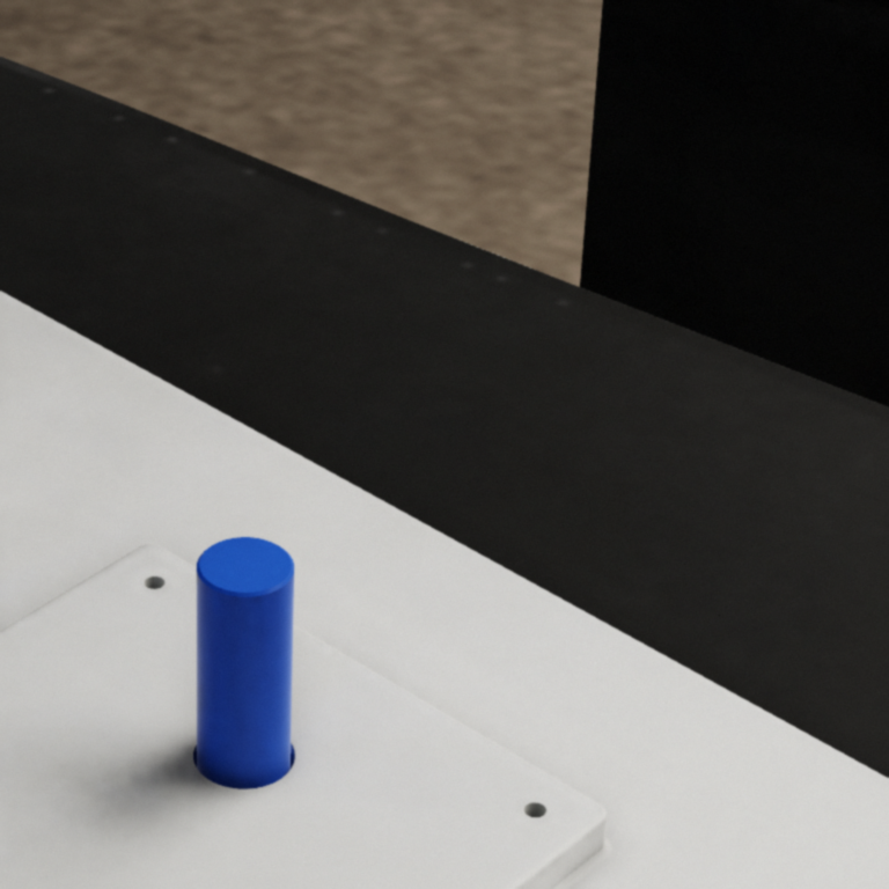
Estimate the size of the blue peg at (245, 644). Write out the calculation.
Real size: about 4.5 cm
Opposite edges: (245, 537), (245, 789)
Size in the image = 789 - 537 = 252 px
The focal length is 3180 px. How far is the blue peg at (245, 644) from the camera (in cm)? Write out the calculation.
Distance = focal length * real size / size in the image = 3180 * 4.5 / 252 = 56.8 cm
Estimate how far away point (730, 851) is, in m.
0.542
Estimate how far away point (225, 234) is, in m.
0.713
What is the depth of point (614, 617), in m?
0.604
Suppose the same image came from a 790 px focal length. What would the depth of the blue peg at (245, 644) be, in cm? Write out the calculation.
Distance = focal length * real size / size in the image = 790 * 4.5 / 252 = 14.1 cm
